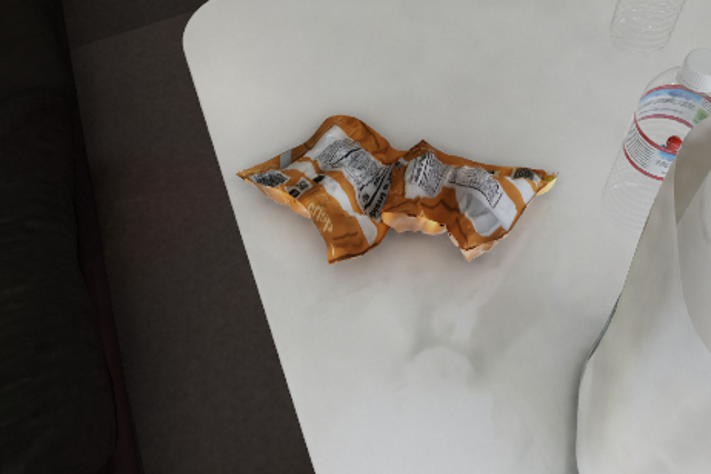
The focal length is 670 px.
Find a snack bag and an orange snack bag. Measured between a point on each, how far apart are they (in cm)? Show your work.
Snack bag: pixel (337, 159), depth ≈ 64.1 cm
Orange snack bag: pixel (485, 219), depth ≈ 55.9 cm
Gap across the image ≈ 13.6 cm
Depth gap = 64.1 − 55.9 = 8.2 cm
Total distance = √(gap across the image² + depth gap²) = √(13.6² + 8.2²) = 15.9 cm
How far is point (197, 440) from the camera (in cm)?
126.5
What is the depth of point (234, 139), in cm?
70.5
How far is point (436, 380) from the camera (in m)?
0.546
